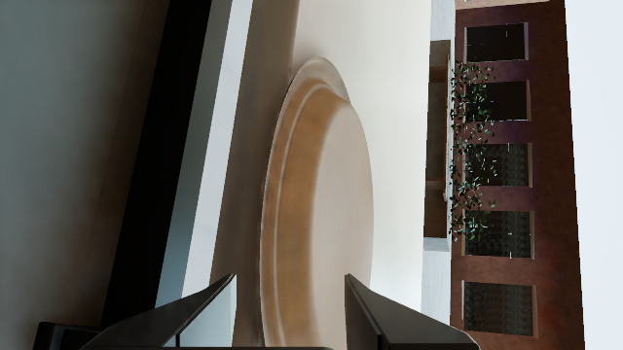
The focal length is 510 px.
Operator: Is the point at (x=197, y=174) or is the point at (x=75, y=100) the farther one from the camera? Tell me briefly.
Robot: The point at (x=197, y=174), by depth.
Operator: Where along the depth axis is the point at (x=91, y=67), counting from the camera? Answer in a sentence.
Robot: It's about 1.189 meters away.
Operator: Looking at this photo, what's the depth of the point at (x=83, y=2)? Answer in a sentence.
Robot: That's 1.164 meters.
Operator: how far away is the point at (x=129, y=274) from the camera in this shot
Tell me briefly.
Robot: Close to 1.240 meters.
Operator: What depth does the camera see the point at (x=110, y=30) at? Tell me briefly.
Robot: Around 1.252 meters.
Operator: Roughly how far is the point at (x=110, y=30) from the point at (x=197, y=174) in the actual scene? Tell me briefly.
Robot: Looks like 0.415 meters.
